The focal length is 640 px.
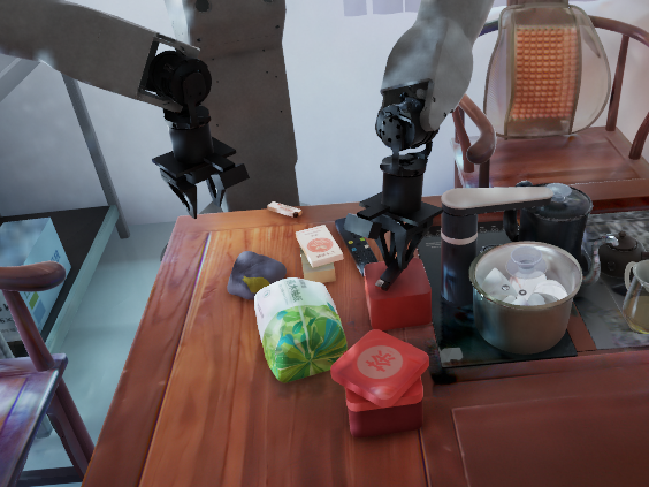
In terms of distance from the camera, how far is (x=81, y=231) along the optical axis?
2.386 metres

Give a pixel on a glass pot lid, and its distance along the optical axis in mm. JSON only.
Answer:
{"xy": [558, 279], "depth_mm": 880}

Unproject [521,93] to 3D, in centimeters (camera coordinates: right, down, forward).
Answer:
(61.9, -46.9, 193.8)

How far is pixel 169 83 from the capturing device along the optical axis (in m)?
0.875

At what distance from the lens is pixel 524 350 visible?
91.0 centimetres

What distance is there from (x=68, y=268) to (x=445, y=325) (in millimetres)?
1559

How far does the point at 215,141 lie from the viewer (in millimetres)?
1006

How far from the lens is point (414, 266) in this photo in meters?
0.985

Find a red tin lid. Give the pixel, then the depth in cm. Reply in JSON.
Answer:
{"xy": [396, 363], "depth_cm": 79.2}

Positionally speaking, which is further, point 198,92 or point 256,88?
point 256,88

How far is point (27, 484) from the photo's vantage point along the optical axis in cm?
157.2

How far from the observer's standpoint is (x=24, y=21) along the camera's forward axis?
0.827 m

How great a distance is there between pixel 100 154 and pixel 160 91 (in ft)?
5.268

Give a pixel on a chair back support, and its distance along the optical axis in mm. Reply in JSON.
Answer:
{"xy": [526, 78], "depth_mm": 1920}

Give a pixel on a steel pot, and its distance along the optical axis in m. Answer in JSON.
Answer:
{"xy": [524, 340], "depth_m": 0.896}

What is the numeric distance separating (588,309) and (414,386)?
15.20 inches

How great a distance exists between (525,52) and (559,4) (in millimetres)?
191

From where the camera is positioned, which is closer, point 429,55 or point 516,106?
point 429,55

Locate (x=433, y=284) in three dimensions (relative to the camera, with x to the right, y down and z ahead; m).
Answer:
(0.188, 0.071, 1.084)

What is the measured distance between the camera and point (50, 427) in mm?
1826

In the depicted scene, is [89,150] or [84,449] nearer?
[84,449]
